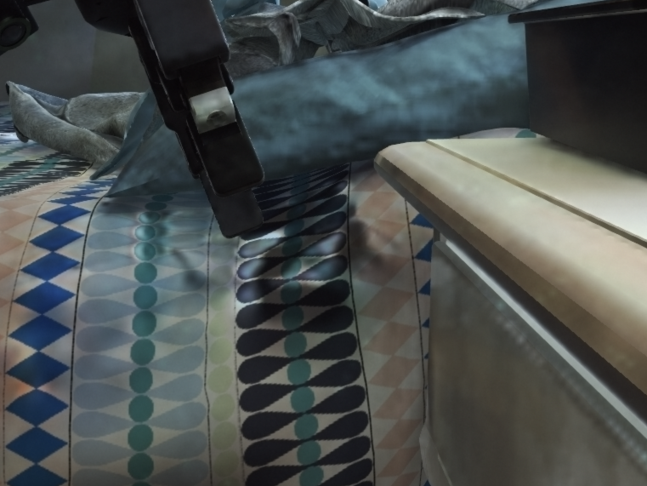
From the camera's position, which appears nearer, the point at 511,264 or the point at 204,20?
the point at 511,264

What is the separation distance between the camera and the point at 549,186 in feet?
0.821

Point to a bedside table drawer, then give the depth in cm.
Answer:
(489, 414), 31.3 cm

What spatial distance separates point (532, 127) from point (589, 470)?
233 millimetres

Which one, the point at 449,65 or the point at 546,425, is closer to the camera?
the point at 546,425

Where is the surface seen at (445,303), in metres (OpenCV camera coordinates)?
(0.068, 0.034, 0.385)

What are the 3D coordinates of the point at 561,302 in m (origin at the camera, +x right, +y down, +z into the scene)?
(0.056, 0.014, 0.162)

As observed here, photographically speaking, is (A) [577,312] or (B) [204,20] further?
(B) [204,20]

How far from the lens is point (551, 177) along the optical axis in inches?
10.65

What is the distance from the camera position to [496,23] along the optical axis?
475 millimetres

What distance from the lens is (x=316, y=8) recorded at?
1.725 ft

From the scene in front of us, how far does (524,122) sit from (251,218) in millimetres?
220

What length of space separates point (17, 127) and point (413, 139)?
2.106 ft

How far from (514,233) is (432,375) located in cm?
22.9

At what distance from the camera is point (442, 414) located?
1.305 feet

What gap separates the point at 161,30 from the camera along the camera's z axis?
10.30 inches

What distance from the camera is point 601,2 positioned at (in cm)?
27.0

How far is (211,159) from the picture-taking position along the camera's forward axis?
279 millimetres
